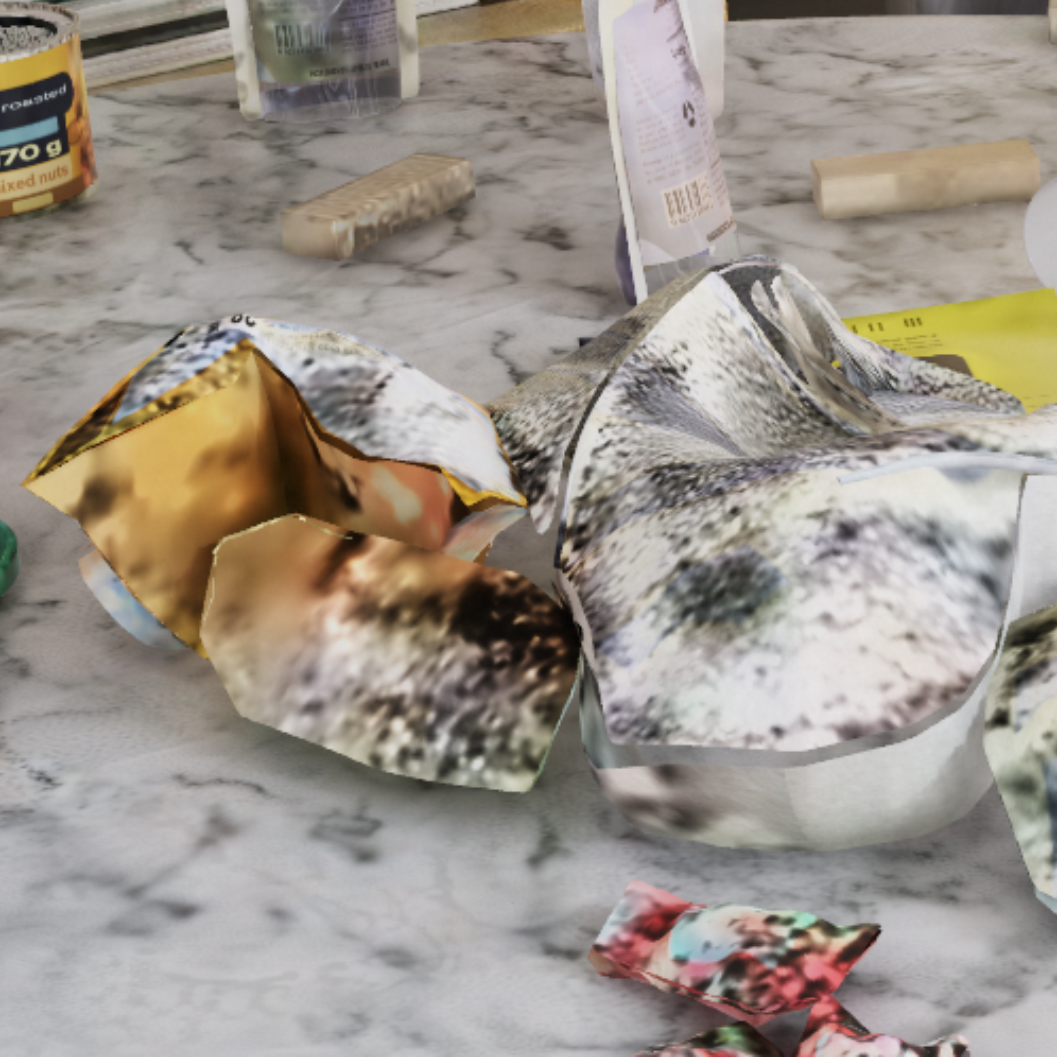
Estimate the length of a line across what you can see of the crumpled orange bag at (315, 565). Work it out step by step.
Real size ≈ 10.0 cm
Opposite edges: (235, 707), (424, 375)
Apparent size = sqrt((424 - 235)^2 + (707 - 375)^2) = 382 px
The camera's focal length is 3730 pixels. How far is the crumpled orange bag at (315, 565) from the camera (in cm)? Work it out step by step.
Distance = focal length * real size / apparent size = 3730 * 10.0 / 382 = 97.6 cm
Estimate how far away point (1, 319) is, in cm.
124.6
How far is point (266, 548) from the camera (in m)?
0.94
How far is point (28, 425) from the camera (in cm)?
114.7
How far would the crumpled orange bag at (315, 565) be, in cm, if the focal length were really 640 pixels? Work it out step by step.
Distance = focal length * real size / apparent size = 640 * 10.0 / 382 = 16.8 cm
